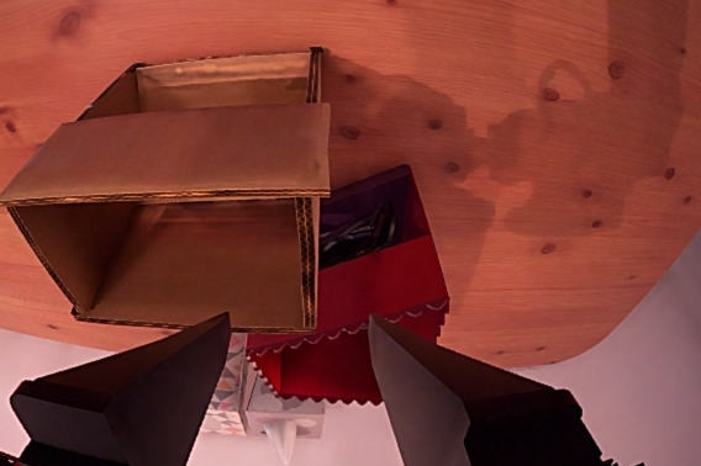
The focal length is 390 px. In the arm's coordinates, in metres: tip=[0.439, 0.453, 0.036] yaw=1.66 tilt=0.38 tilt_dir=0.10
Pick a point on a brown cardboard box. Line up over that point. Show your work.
Brown cardboard box: pixel (203, 229)
Spot straight below the gripper: (301, 254)
Offset right in the image ≈ -0.072 m
Offset up in the image ≈ -0.061 m, ignoring height (the point only appears above the landing spot because of the viewpoint)
Image right, in the arm's axes = (cos(yaw), sin(yaw)) = (cos(1.66), sin(1.66)) = (-0.089, 0.996)
Image up, in the arm's axes = (-sin(yaw), cos(yaw)) = (-0.996, -0.089)
Move = offset right * image right + offset up * image up = -0.072 * (-0.089, 0.996) + (-0.061) * (-0.996, -0.089) = (0.067, -0.066) m
Target = tip + move = (0.439, 0.453) + (0.067, -0.066) = (0.506, 0.387) m
Length of the move = sqrt(0.067^2 + (-0.066)^2) = 0.094 m
Lined up before moving (within 0.02 m)? 0.094 >= 0.02, so no
